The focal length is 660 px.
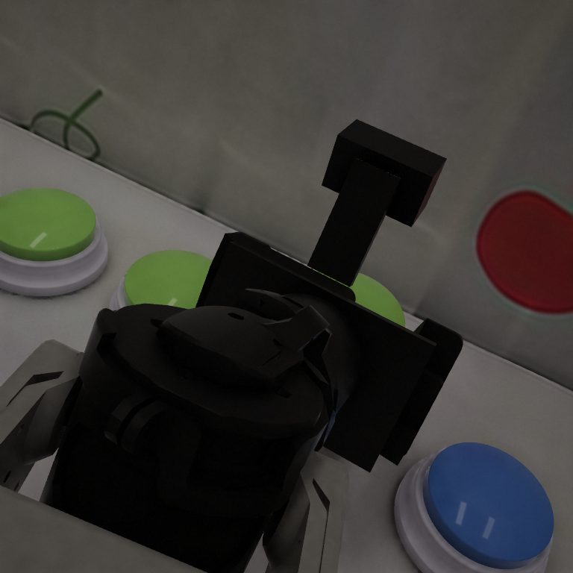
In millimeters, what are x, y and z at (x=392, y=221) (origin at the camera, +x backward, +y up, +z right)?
(-476, 47, 76)

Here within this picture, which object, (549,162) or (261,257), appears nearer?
(261,257)

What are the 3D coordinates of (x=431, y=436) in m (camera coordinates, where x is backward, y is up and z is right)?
(-0.422, -0.096, 0.093)

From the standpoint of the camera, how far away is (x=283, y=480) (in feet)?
0.525

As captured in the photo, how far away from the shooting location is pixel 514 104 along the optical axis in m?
0.391

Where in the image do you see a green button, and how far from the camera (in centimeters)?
[41, 244], 42.4 centimeters

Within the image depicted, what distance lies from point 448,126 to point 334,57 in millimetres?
86

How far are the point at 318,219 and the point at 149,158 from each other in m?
0.153

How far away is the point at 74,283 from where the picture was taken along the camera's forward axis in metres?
0.443

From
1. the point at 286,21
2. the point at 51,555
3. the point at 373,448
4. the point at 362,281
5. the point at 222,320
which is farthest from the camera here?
the point at 286,21

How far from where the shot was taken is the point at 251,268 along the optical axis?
0.298 m

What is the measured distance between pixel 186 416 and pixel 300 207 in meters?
0.372

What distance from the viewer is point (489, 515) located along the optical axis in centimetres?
33.8

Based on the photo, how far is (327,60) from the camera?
432mm

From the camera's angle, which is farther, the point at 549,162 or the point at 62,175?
the point at 62,175

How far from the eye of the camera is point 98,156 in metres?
0.568

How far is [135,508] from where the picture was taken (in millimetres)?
156

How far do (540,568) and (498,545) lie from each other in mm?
44

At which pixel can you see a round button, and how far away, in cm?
[506,512], 34.0 cm
